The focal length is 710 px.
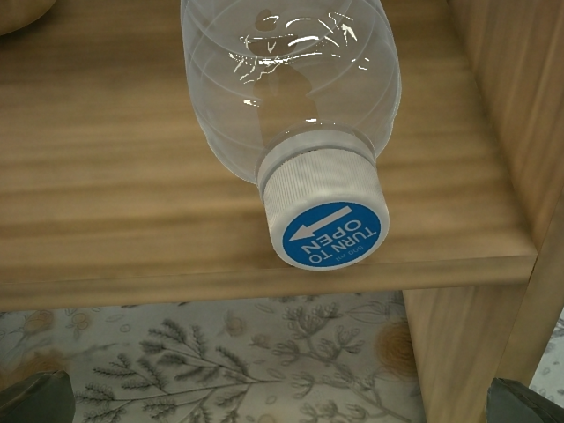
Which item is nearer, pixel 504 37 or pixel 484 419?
pixel 504 37

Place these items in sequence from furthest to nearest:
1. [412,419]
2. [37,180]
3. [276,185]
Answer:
1. [412,419]
2. [37,180]
3. [276,185]

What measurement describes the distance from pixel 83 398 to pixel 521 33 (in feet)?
1.062

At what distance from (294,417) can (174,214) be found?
0.722ft

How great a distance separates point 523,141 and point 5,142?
172 millimetres

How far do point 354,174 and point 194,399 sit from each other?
0.919ft

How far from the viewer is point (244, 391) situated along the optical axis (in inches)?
16.39

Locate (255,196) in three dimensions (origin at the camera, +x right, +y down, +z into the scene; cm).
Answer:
(-0.9, -0.5, 22.6)

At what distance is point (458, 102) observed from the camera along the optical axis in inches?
9.96

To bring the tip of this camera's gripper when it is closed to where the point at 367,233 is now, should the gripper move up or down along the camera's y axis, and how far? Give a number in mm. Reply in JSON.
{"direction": "up", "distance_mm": 22}

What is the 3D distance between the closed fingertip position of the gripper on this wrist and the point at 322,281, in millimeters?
73

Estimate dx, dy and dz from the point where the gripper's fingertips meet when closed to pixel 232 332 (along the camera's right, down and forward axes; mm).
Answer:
(-30, 49, 304)

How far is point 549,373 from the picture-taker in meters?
0.417

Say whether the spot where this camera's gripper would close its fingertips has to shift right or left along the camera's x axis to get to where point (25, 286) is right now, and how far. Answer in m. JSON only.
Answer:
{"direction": "left", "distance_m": 0.074}

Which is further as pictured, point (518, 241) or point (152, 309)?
point (152, 309)

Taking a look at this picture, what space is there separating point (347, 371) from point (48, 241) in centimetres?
24.9

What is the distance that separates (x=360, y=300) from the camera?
1.498 feet

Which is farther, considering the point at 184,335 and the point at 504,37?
the point at 184,335

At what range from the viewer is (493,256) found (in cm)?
20.6

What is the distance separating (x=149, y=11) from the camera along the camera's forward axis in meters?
0.302

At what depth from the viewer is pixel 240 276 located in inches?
8.18

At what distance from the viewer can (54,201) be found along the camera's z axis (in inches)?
8.96

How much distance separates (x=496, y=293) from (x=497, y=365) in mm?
27

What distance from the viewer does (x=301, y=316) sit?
45.0 cm

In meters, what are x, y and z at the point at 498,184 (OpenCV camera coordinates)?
(0.069, -0.009, 0.225)

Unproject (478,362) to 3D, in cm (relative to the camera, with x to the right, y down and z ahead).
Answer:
(7.7, 5.9, 27.9)

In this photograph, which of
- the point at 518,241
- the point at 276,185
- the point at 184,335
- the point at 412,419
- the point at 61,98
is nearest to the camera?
the point at 276,185
